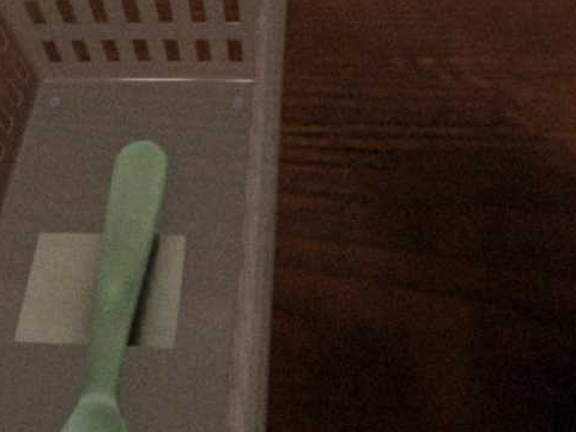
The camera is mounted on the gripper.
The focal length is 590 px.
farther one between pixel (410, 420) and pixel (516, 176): Pixel (516, 176)
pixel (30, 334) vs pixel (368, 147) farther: Pixel (368, 147)
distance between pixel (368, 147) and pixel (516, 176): 6 cm
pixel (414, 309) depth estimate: 21 cm
